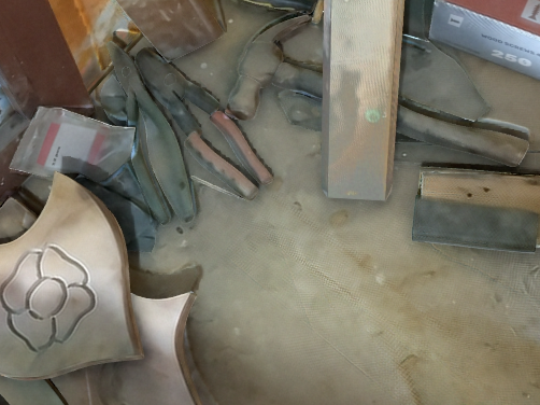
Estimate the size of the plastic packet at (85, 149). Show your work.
Real size ~ 11.2 cm
Endpoints: (23, 135), (127, 160)
Size in the image = sqrt((127 - 23)**2 + (160 - 135)**2) = 107 px
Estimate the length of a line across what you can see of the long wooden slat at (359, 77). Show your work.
Real size ~ 7.0 cm
Endpoints: (322, 76), (399, 80)
Size in the image = sqrt((399 - 322)**2 + (80 - 76)**2) = 77 px
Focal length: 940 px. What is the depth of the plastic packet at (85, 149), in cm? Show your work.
Depth = focal length * real size / size in the image = 940 * 11.2 / 107 = 98.4 cm
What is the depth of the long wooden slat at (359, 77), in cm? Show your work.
Depth = focal length * real size / size in the image = 940 * 7.0 / 77 = 85.5 cm
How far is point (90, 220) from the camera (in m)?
0.895
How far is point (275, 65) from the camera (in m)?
0.998
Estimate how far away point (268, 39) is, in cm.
101.1
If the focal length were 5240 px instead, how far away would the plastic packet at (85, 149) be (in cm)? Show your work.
Depth = focal length * real size / size in the image = 5240 * 11.2 / 107 = 548.5 cm
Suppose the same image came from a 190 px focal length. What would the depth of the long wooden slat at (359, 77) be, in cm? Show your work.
Depth = focal length * real size / size in the image = 190 * 7.0 / 77 = 17.3 cm
